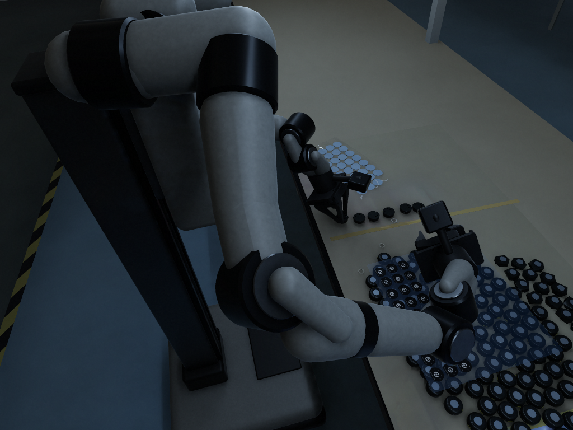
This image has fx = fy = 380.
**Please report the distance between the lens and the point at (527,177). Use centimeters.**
Around 104.1 cm

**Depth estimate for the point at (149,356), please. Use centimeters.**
Around 153.1 cm

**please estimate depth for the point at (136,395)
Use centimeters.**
Around 142.8 cm

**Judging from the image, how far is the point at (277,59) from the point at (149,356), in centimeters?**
Around 143.8 cm

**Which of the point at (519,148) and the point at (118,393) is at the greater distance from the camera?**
The point at (118,393)

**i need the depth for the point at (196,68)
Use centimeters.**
Around 40.3 cm

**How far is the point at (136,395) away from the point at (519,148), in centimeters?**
Around 154.6 cm

